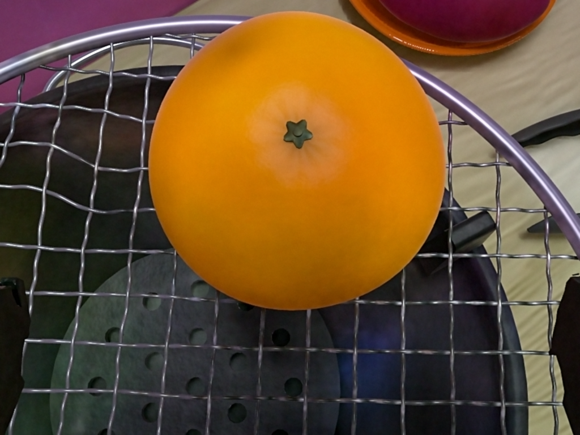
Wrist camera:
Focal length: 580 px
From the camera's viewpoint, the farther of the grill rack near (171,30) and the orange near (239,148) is the grill rack.
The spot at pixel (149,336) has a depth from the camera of 25.3 centimeters.
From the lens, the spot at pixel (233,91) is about 12.5 centimeters away.
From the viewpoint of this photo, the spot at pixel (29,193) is 23.3 centimeters away.
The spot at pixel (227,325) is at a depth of 25.4 centimeters.
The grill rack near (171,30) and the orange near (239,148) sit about 8.8 centimeters from each other.
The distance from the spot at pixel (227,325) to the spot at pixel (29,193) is 9.9 centimeters.
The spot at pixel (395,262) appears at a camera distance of 13.7 centimeters.
